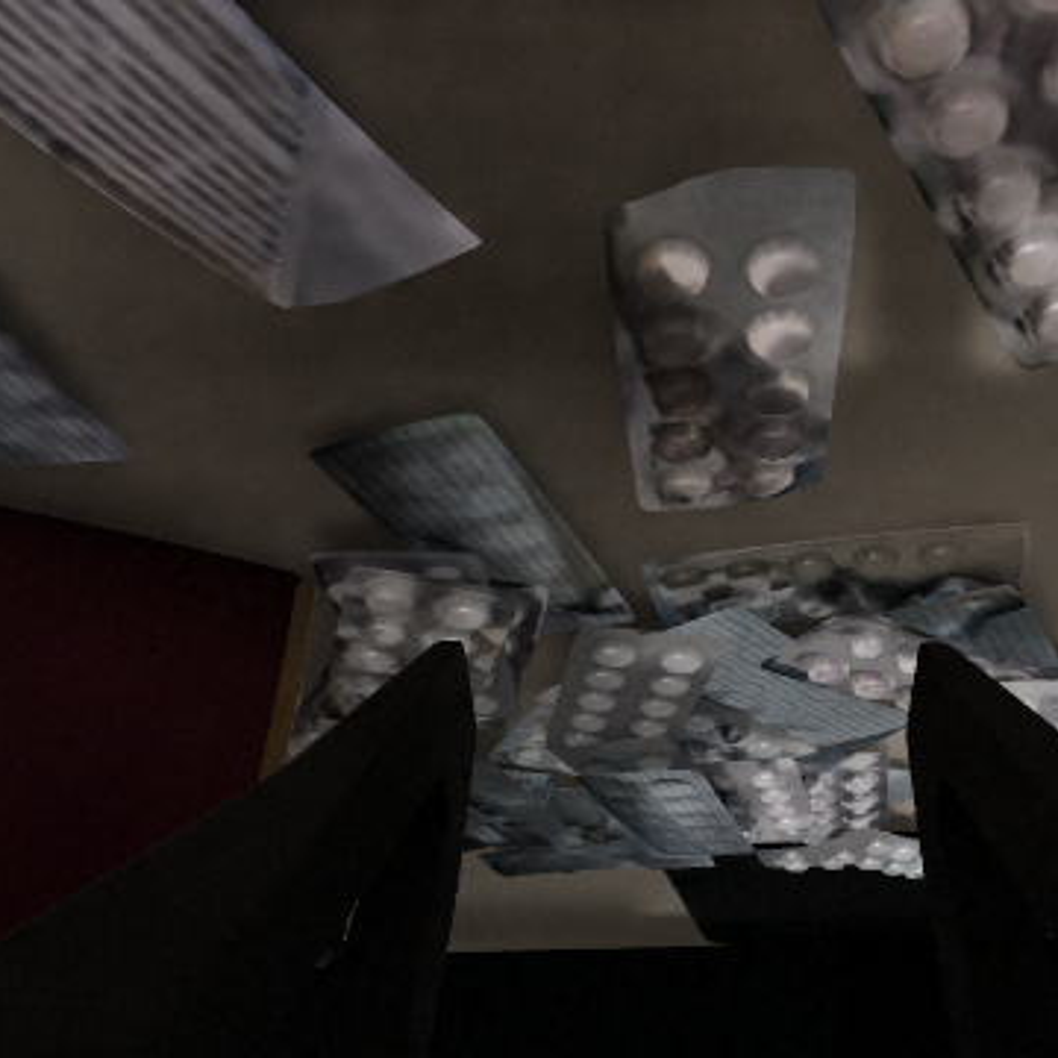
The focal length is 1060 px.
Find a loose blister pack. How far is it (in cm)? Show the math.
Pixel: (709, 377)
Endpoints: (614, 339), (840, 339)
Size in pixels = 840 - 614 = 226 px
True size ≈ 3.5 cm
Distance from the camera = focal length × true size / size in pixels = 1060 × 3.5 / 226 = 16.4 cm
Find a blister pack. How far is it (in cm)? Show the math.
Pixel: (612, 697)
Endpoints: (561, 687), (698, 698)
Size in pixels = √((698 - 561)² + (698 - 687)²) = 137 px
True size ≈ 3.4 cm
Distance from the camera = focal length × true size / size in pixels = 1060 × 3.4 / 137 = 26.3 cm
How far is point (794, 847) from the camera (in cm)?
38.4
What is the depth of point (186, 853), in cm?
7.1
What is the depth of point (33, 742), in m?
0.188
